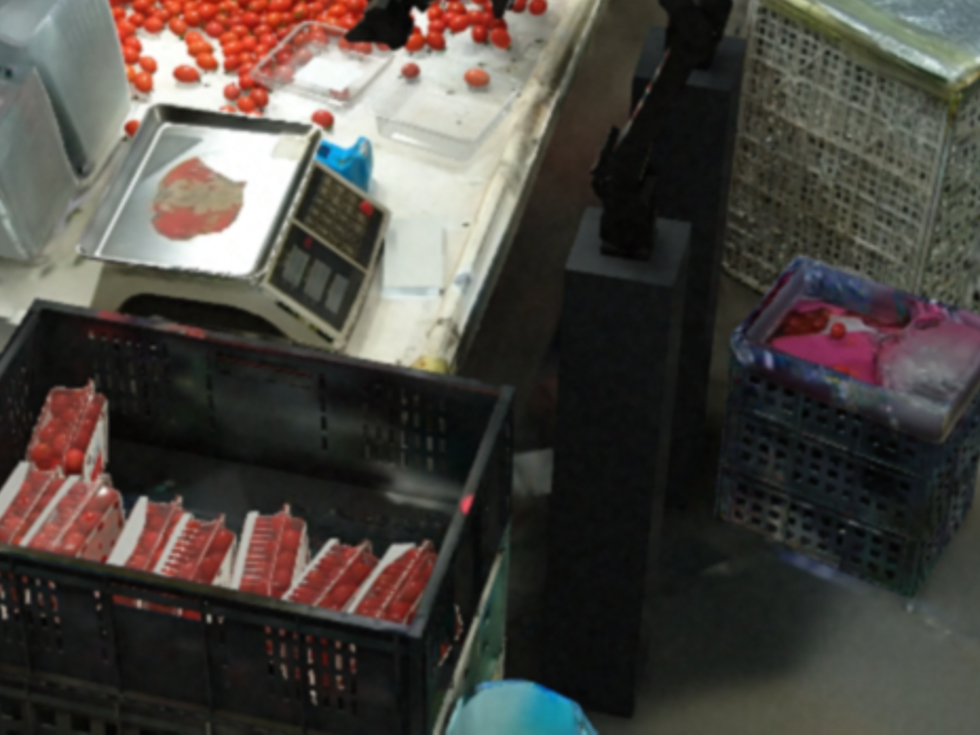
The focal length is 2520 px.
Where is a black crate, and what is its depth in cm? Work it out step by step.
Location: (208, 660)
Endpoints: (168, 707), (236, 336)
Size in pixels = sqrt((236 - 168)**2 + (707 - 336)**2) = 377 px
Real size ~ 44.7 cm
Depth = focal length * real size / size in pixels = 2520 * 44.7 / 377 = 298.8 cm
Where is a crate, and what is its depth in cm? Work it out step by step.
Location: (793, 442)
Endpoints: (805, 557), (896, 287)
Size in pixels = sqrt((896 - 805)**2 + (557 - 287)**2) = 285 px
Real size ~ 44.8 cm
Depth = focal length * real size / size in pixels = 2520 * 44.8 / 285 = 396.1 cm
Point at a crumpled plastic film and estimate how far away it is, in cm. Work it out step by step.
Location: (930, 372)
Endpoints: (881, 338), (962, 371)
Size in pixels = sqrt((962 - 881)**2 + (371 - 338)**2) = 87 px
Real size ~ 13.4 cm
Depth = focal length * real size / size in pixels = 2520 * 13.4 / 87 = 388.1 cm
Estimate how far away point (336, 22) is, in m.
3.577
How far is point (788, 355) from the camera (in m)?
3.769
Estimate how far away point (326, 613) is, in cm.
264.4
